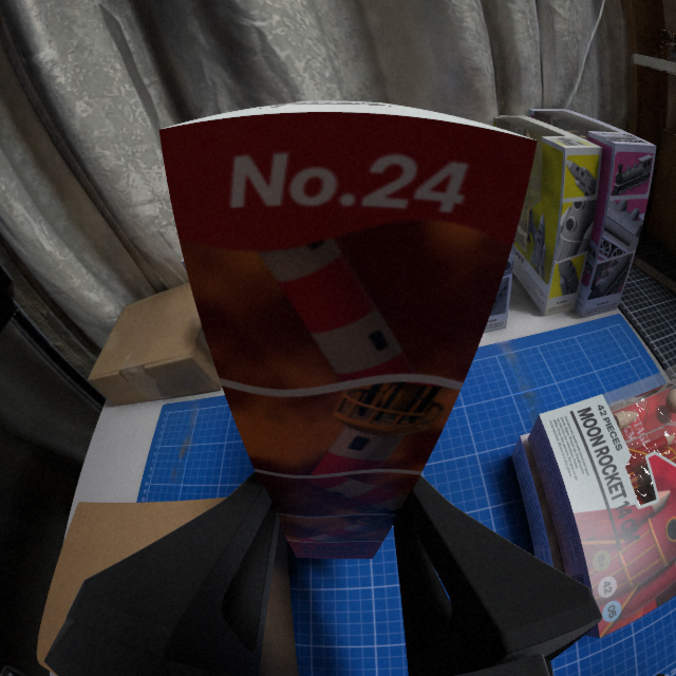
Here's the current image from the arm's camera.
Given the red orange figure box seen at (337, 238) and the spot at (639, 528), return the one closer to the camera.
red orange figure box seen at (337, 238)
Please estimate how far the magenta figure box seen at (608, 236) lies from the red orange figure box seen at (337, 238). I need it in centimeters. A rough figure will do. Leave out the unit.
35
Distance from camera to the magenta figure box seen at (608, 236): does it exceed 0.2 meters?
yep
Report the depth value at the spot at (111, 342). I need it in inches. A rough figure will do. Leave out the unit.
16
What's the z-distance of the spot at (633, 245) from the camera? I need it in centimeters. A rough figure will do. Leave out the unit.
24
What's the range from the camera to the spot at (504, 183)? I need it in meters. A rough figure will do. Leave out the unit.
0.03
